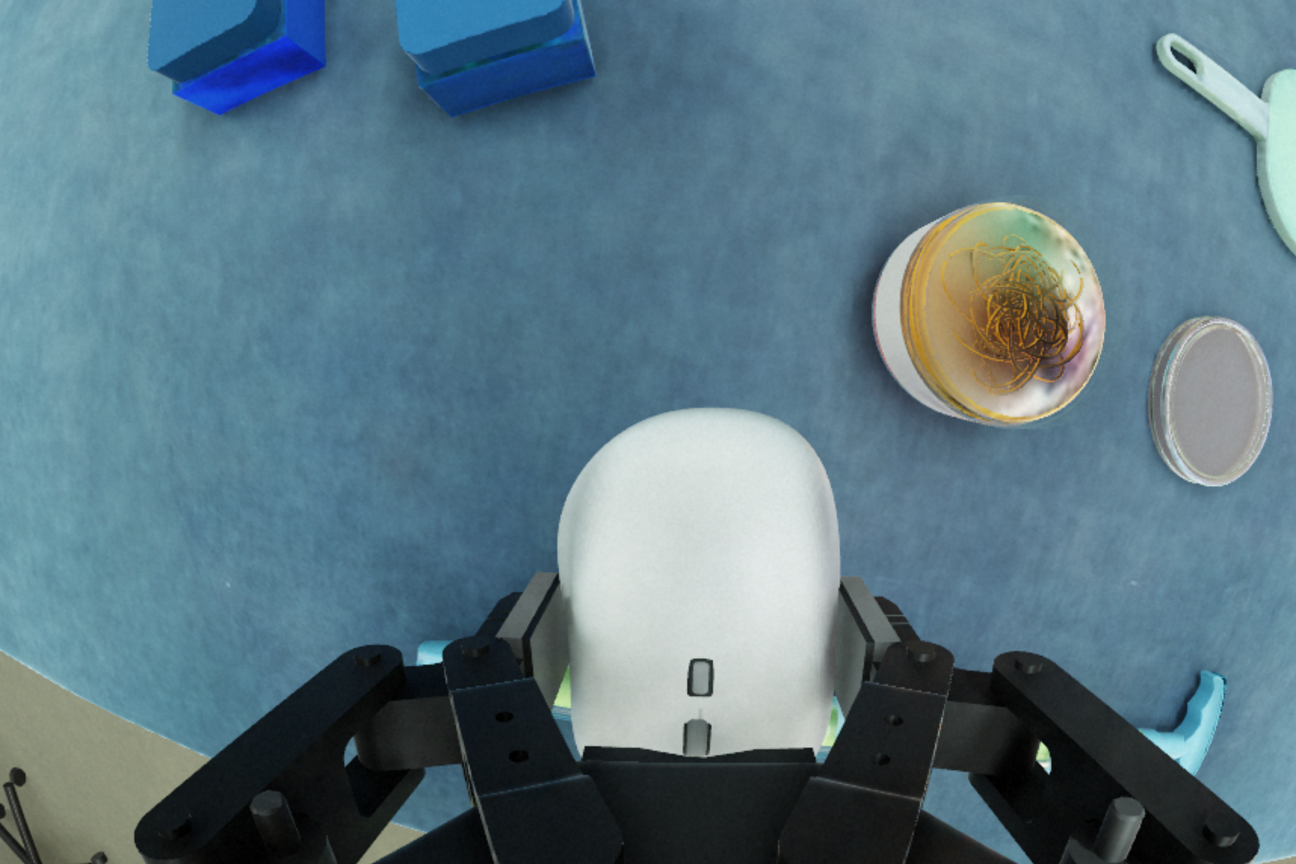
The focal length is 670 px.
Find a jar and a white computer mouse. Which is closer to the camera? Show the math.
Jar: at (996, 314), depth ≈ 19.7 cm
White computer mouse: at (736, 562), depth ≈ 11.8 cm
Compare the depths: 11.8 < 19.7
Closer: white computer mouse
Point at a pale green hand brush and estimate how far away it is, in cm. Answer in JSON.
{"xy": [1290, 135], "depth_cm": 22.5}
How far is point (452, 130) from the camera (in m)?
0.229
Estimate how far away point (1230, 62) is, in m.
0.226
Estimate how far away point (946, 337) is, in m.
0.201
